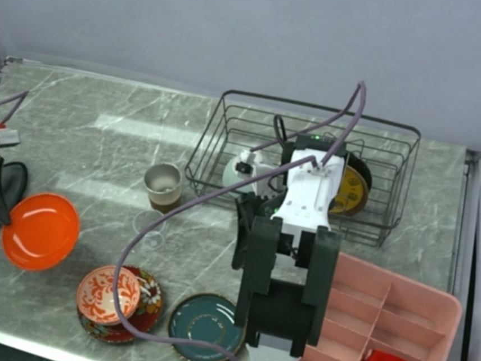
What's the minimum gripper opening that fits around the orange plate seen at (34, 236)?
[A] 31.7 cm [B] 15.2 cm
Answer: [B]
distance from camera to the black wire dish rack seen at (376, 119)?
[A] 201.6 cm [B] 61.6 cm [C] 34.0 cm [D] 111.4 cm
Answer: [D]
